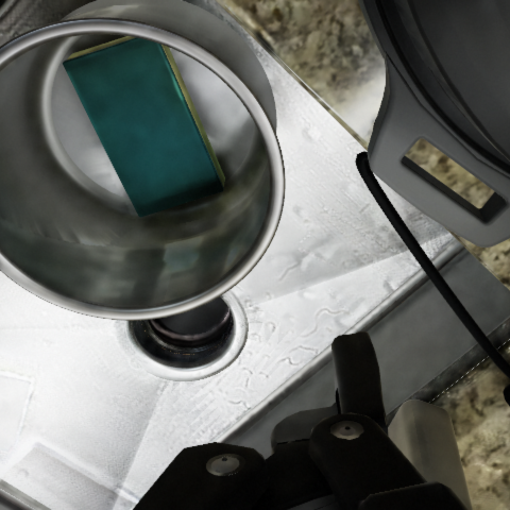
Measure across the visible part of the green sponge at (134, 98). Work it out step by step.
Actual size ≈ 12.8 cm
Edge pixels: (109, 41), (180, 204)
Size in pixels = √((180 - 109)² + (204 - 41)²) = 178 px
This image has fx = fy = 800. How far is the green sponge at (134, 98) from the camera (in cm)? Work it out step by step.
Depth = focal length · actual size / size in pixels = 800 · 12.8 / 178 = 57.5 cm
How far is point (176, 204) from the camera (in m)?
0.611
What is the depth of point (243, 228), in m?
0.563
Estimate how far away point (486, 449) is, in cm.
59.5
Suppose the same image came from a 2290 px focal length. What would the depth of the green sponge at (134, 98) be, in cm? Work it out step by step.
Depth = focal length · actual size / size in pixels = 2290 · 12.8 / 178 = 164.7 cm
